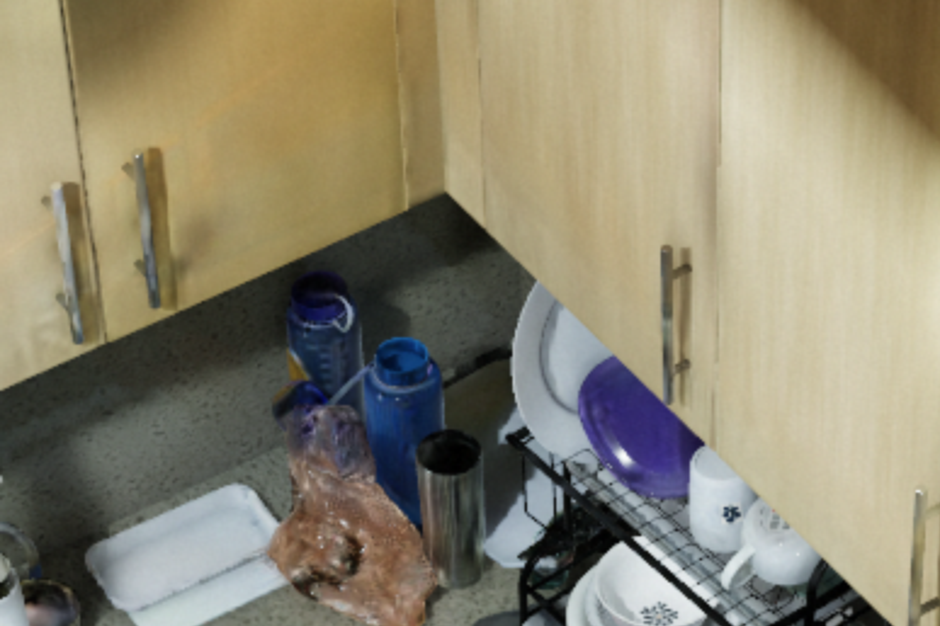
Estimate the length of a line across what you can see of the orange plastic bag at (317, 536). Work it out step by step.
Actual size ≈ 15.7 cm
Edge pixels: (272, 560), (391, 499)
Size in pixels = √((391 - 272)² + (560 - 499)²) = 134 px
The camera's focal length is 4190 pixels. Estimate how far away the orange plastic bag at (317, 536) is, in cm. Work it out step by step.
Distance from the camera = focal length × actual size / size in pixels = 4190 × 15.7 / 134 = 490.9 cm
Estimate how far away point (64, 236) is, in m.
4.145
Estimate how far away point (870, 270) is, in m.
3.767
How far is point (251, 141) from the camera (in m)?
4.265
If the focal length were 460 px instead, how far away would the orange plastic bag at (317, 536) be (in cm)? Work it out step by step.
Distance from the camera = focal length × actual size / size in pixels = 460 × 15.7 / 134 = 53.9 cm
